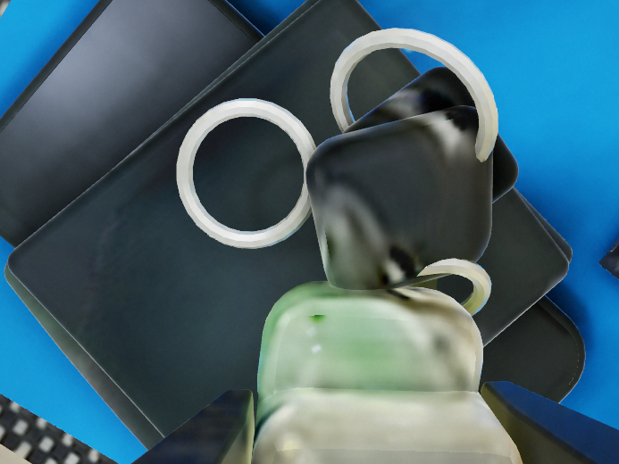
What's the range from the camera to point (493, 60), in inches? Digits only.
7

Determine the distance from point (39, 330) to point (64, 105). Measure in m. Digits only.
0.06

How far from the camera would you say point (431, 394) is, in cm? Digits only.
10

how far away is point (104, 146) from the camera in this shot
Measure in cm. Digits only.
17

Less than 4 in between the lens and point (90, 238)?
No

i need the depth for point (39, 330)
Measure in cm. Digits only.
18

